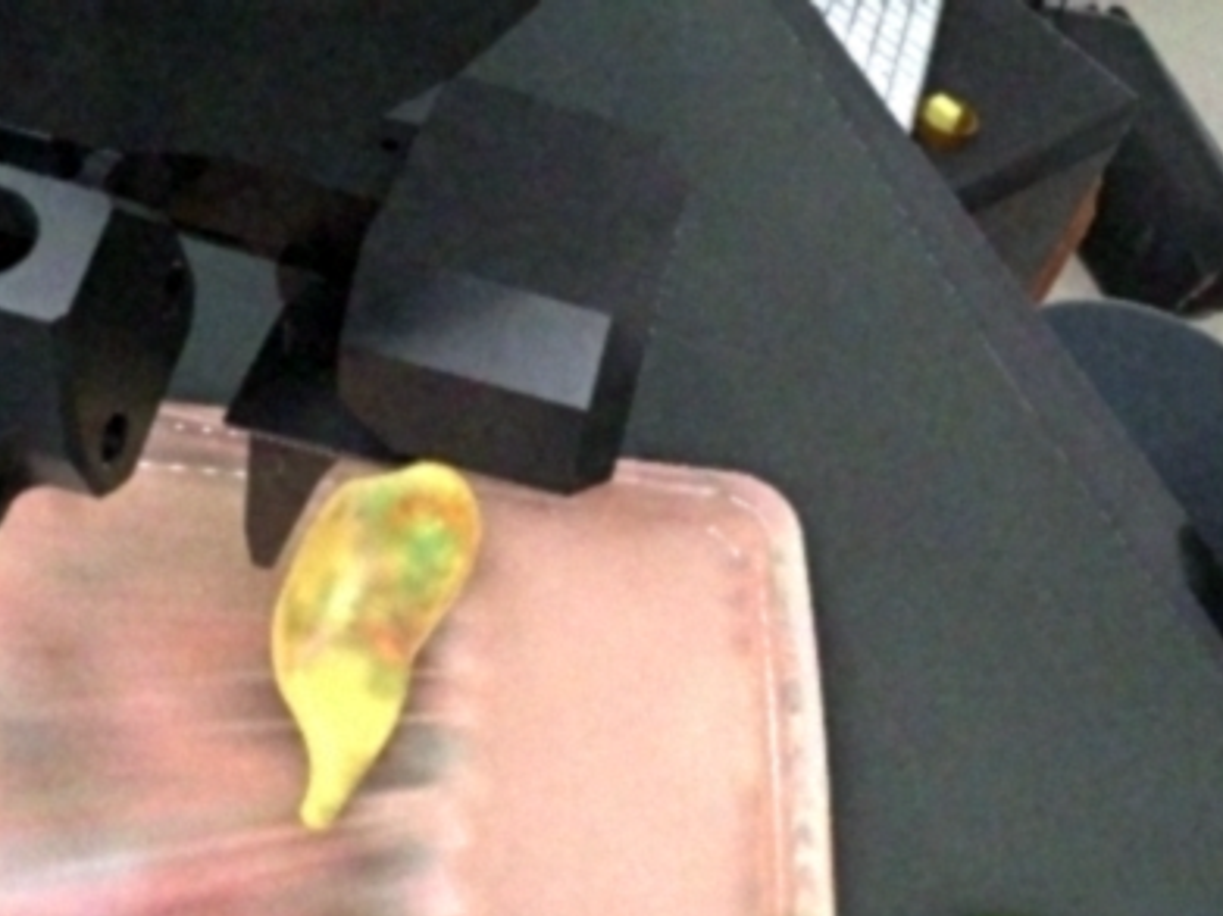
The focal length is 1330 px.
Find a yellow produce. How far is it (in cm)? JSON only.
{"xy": [342, 667], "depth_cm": 29.2}
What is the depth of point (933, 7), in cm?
98.0
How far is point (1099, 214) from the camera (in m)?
1.63
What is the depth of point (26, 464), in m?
0.14
